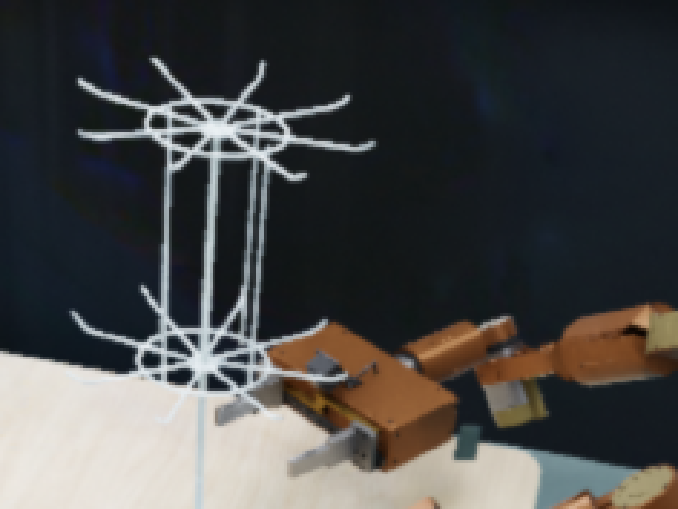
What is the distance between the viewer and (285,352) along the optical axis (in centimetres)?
129.1

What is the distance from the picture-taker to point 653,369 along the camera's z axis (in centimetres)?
119.3

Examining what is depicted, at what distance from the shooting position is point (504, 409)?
136.9 centimetres

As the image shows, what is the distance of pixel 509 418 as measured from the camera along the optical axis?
4.488 feet

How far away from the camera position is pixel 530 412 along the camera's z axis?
1366 millimetres

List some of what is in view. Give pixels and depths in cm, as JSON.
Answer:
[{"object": "white wire hook stand", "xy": [202, 360], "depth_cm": 112.6}]

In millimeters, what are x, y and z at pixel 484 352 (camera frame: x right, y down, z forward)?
(133, 90, 1351)

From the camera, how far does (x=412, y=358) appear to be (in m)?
1.313

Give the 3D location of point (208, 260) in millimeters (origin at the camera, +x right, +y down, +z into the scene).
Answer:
(-97, 4, 1087)

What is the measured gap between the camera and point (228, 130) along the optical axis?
3.412ft

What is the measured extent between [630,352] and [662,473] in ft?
0.927

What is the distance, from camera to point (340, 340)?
1.314m
